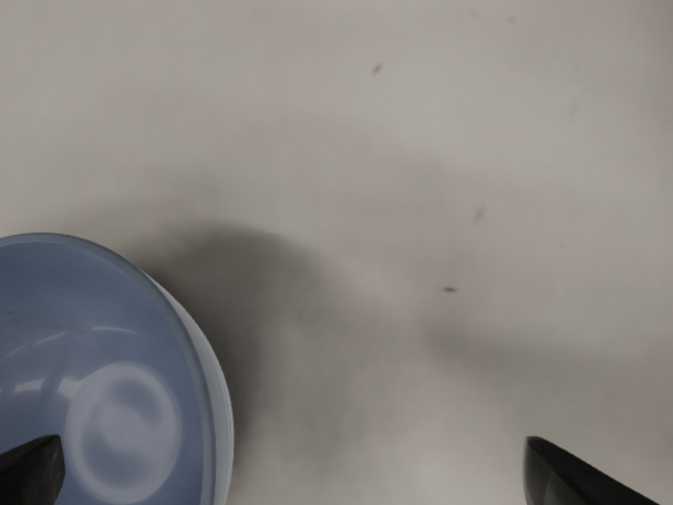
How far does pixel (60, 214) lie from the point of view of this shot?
22.3 cm
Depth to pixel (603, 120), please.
17.1 cm
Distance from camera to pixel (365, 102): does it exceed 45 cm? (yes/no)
No
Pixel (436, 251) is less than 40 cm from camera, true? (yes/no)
Yes
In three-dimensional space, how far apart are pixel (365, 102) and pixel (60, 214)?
14.9 cm
